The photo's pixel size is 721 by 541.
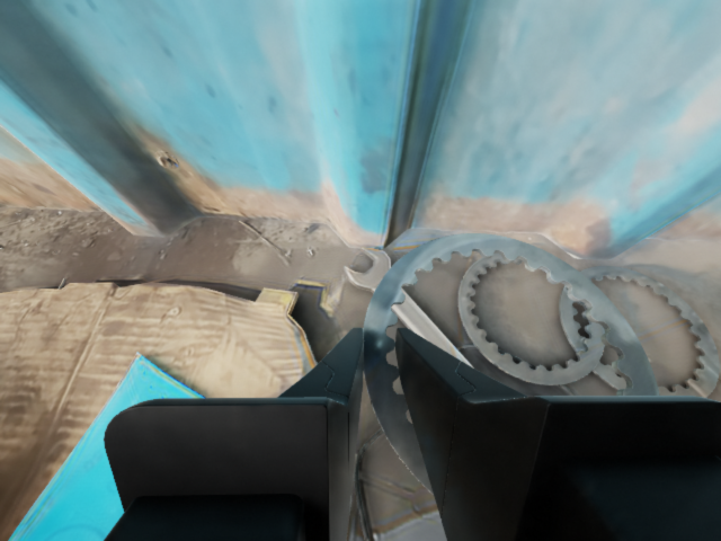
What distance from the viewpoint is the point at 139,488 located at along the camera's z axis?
35 millimetres

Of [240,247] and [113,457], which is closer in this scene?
[113,457]

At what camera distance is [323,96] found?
0.485ft

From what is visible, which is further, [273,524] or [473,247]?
[473,247]

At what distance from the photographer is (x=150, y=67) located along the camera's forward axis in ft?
0.502

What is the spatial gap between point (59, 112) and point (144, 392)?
18.5 centimetres

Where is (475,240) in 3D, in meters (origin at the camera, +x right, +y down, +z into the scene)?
(0.059, -0.015, 0.133)

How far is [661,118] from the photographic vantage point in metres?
0.160

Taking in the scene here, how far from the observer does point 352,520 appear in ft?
0.537

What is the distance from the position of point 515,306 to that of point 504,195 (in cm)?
9.7

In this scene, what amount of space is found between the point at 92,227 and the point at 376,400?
1.126 ft

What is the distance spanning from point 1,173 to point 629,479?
43.2 cm

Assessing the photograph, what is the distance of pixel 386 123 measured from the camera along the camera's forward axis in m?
0.146

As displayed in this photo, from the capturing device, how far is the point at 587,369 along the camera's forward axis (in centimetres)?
19.9

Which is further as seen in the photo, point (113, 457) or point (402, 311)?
point (402, 311)

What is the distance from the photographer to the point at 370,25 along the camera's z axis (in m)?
0.111

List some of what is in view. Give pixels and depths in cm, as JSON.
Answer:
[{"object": "toothed steel ring", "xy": [638, 371], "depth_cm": 10.4}]

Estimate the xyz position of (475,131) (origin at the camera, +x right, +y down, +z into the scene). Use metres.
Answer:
(0.078, -0.094, 0.175)
